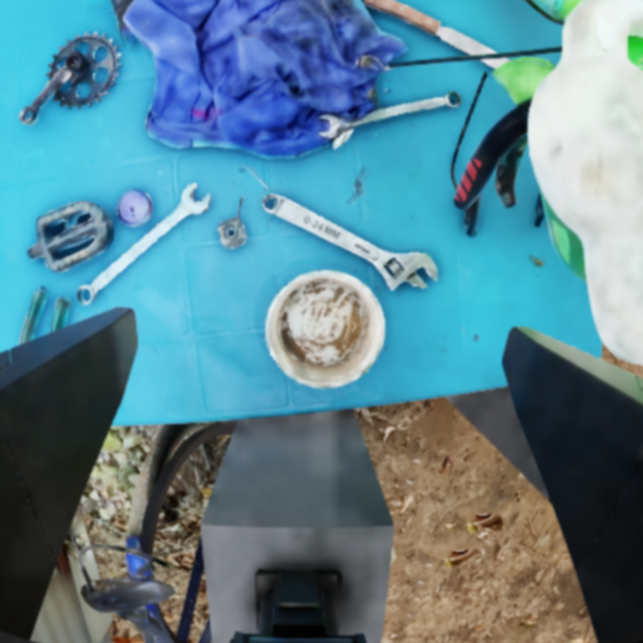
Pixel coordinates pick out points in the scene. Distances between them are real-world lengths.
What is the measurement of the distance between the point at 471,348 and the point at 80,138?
483 millimetres

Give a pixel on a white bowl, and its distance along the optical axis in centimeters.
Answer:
(315, 342), 50.2 centimeters

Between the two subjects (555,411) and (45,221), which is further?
(45,221)

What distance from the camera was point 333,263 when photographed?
0.496 meters

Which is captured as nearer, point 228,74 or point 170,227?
point 228,74

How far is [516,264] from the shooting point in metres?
0.506

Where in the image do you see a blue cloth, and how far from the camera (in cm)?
(218, 60), 42.1 cm

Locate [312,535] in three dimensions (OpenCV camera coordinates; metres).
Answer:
(-0.006, 0.156, 0.335)

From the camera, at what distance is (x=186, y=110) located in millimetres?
441

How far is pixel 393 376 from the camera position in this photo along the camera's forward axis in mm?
515

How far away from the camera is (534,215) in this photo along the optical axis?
499mm

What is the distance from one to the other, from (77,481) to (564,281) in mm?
542

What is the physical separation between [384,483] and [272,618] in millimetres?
1024

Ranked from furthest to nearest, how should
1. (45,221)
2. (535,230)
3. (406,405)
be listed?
(406,405) → (535,230) → (45,221)

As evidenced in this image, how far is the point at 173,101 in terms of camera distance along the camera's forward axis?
43.9 centimetres

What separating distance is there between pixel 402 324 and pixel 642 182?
0.371m

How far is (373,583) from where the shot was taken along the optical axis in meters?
0.344

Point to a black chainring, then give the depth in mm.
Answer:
(78, 69), 433 mm

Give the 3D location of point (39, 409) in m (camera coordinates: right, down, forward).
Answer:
(-0.044, 0.014, 0.067)

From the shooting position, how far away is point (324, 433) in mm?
528
